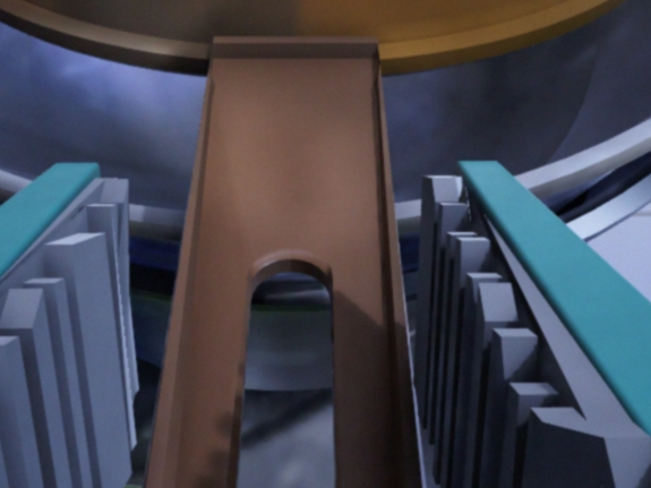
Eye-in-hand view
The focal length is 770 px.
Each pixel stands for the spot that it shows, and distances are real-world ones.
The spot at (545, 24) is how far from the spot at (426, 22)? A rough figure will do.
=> 2 centimetres
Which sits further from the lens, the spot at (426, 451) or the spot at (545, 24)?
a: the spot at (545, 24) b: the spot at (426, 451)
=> b
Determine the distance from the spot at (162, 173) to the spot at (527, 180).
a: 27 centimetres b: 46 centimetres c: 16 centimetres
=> c
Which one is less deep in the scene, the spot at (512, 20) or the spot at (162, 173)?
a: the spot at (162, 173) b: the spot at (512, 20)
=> b
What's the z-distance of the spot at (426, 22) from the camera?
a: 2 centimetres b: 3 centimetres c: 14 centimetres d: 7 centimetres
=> c
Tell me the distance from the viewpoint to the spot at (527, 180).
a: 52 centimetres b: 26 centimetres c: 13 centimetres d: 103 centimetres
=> c
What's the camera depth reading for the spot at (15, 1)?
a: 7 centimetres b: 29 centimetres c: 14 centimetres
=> c
